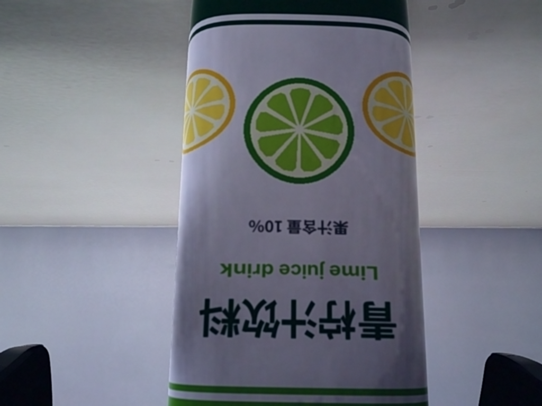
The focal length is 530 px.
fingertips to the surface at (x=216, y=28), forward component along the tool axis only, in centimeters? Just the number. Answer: 3.1
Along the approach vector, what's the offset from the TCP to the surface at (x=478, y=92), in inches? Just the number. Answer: 5.1
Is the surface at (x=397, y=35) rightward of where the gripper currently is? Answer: Yep
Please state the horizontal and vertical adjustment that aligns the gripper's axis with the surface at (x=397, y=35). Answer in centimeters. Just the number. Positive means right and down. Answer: [3.1, -7.4]
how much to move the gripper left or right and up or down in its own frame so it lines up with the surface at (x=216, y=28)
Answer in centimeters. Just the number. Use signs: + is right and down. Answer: [-1.1, -7.5]
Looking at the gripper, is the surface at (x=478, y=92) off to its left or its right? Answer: right
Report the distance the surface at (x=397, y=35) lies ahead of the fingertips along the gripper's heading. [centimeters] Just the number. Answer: 3.0
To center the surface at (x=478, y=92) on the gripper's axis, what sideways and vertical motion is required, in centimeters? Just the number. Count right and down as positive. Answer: [9.6, -5.4]
